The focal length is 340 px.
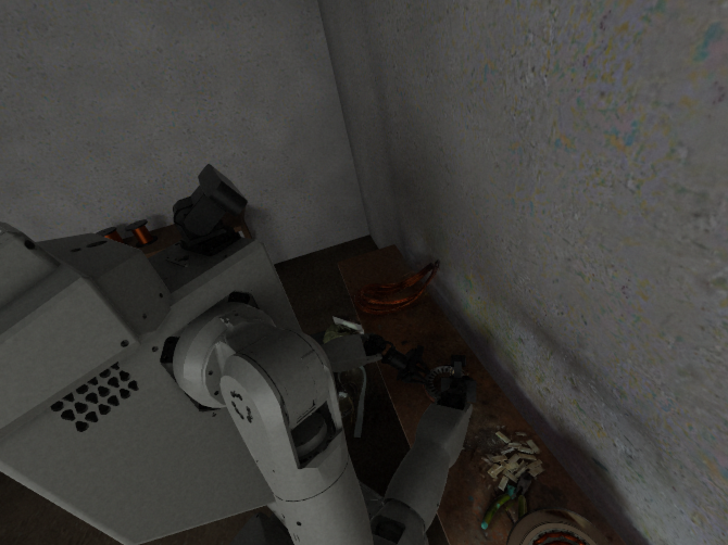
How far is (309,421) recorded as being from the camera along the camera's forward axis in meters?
0.47

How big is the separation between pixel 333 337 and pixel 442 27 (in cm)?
168.8

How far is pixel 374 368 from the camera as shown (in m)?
1.94

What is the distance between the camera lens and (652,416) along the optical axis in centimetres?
62.2

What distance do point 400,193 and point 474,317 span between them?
82.3 cm

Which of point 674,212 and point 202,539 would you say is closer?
point 674,212

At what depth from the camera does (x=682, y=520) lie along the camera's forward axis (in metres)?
0.62

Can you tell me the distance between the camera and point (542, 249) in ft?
2.62

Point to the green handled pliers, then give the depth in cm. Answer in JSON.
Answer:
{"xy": [524, 476], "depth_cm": 86.4}

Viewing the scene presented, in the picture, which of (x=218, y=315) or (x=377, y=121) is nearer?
(x=218, y=315)

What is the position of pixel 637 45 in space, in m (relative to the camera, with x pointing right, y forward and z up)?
(0.371, 0.475, 0.307)

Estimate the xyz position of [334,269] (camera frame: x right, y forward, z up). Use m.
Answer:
(-0.260, 2.962, 0.015)

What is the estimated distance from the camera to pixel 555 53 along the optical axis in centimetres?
60.9

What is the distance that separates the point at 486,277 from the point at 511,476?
582 millimetres

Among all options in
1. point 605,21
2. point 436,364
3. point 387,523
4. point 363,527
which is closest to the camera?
point 363,527

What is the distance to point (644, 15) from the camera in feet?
1.50

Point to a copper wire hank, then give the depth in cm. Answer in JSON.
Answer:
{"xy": [371, 287], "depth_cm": 171.5}

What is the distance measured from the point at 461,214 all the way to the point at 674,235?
0.71m

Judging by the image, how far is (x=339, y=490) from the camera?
43.1 cm
